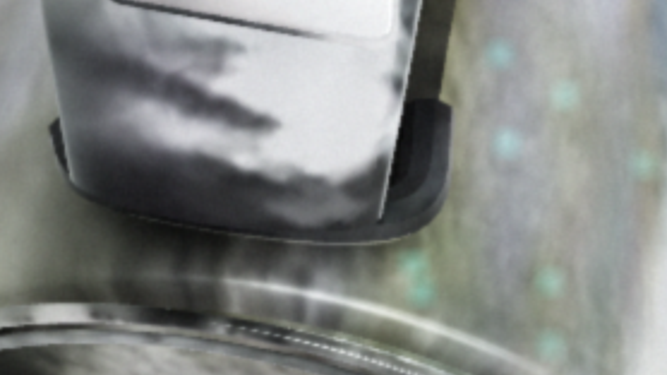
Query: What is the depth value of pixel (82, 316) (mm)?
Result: 183 mm from the camera.
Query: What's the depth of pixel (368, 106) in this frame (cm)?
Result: Close to 16 cm.
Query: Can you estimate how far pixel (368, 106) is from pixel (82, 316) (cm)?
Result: Straight line: 4 cm.
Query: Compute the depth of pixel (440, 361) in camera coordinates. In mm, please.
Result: Approximately 184 mm.
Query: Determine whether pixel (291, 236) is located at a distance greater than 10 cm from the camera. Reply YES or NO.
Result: YES
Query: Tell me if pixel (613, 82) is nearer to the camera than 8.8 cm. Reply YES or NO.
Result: NO
